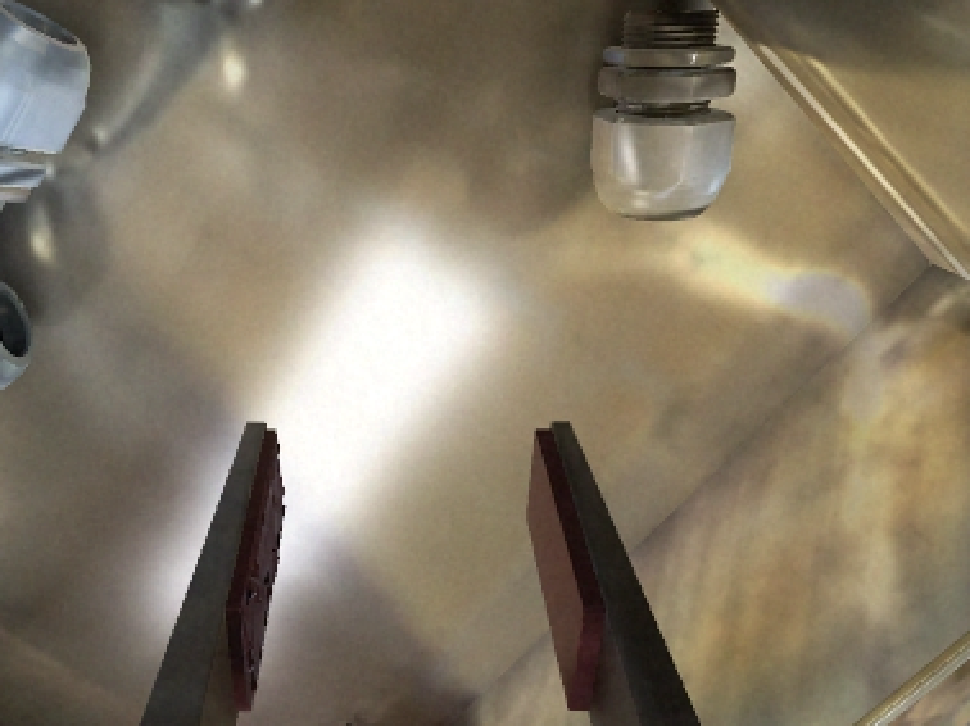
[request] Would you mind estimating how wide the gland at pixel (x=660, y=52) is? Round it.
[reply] about 0.03 m
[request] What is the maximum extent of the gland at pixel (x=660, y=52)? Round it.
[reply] about 0.05 m
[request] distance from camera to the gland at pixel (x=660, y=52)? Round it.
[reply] about 0.18 m
